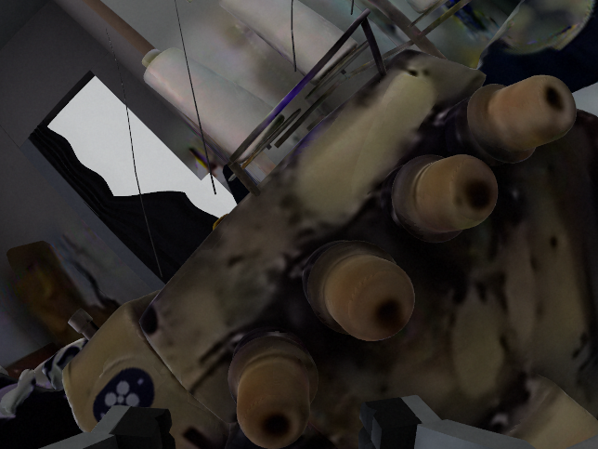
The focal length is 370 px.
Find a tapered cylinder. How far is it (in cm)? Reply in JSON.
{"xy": [273, 361], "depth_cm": 9.9}
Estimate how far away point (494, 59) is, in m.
0.432
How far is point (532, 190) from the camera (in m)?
0.113
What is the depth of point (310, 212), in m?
0.125
